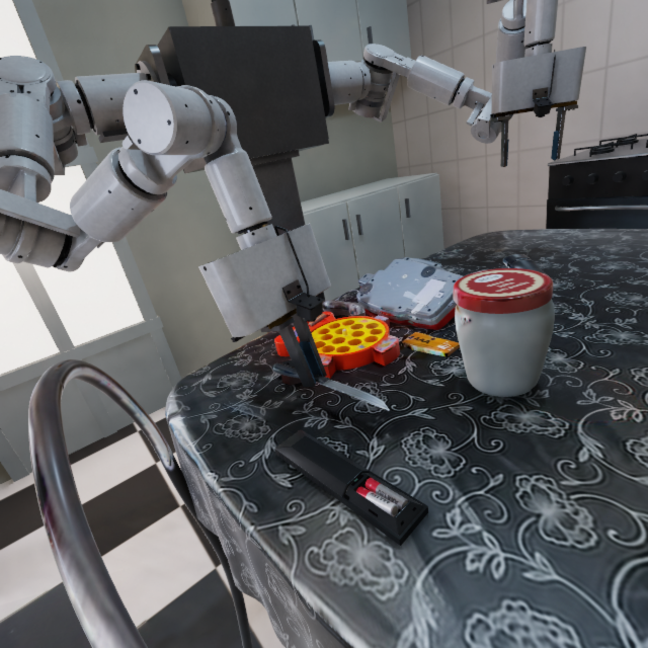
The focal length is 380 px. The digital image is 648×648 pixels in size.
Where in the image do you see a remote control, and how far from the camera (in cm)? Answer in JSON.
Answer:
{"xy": [317, 461], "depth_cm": 39.7}

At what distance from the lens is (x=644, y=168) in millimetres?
1306

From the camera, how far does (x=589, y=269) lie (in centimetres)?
75.8

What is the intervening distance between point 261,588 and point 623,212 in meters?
1.671

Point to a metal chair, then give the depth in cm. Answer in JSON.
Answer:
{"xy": [62, 508], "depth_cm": 21.6}

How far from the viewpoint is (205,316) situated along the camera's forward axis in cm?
214.1

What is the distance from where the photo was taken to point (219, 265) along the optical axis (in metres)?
0.397

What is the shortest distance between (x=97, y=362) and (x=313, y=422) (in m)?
1.720

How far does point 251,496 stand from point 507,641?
24.4cm

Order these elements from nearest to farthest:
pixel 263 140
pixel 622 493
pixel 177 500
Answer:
pixel 622 493 < pixel 263 140 < pixel 177 500

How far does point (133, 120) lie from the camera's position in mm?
348

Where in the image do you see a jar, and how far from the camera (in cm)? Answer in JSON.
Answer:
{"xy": [499, 348], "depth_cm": 41.6}

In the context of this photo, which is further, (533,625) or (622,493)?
(622,493)

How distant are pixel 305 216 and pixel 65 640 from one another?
1.733 meters

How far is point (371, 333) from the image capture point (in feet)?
2.106

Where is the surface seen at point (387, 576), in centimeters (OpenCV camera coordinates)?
(4.9, 19.5, 29.4)

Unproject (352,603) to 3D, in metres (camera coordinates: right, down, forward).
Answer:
(0.021, 0.206, 0.281)

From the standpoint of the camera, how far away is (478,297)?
408 millimetres

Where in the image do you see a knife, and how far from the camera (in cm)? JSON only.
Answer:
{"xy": [368, 399], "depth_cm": 44.6}

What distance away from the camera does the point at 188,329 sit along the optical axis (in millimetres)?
2099

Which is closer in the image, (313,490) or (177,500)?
(313,490)
